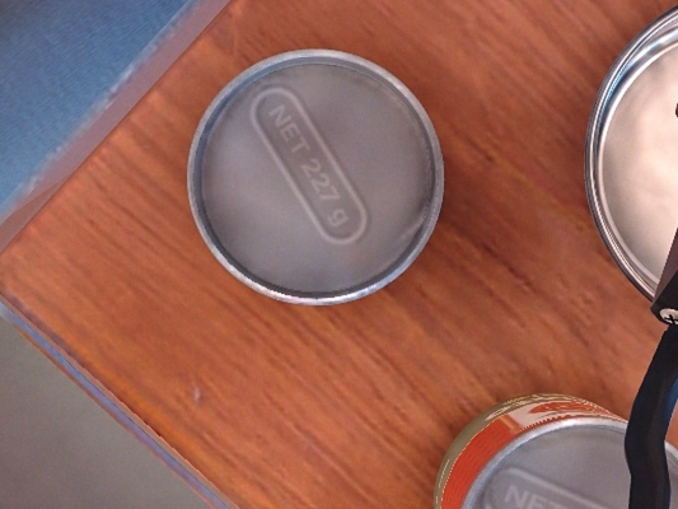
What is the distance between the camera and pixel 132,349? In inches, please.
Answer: about 19.1 inches
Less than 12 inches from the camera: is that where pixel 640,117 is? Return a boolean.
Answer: false
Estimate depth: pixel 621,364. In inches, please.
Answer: about 19.1 inches
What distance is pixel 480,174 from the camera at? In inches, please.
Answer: about 19.1 inches
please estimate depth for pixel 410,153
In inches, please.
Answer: about 17.2 inches
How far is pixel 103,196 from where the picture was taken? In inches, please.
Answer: about 19.1 inches
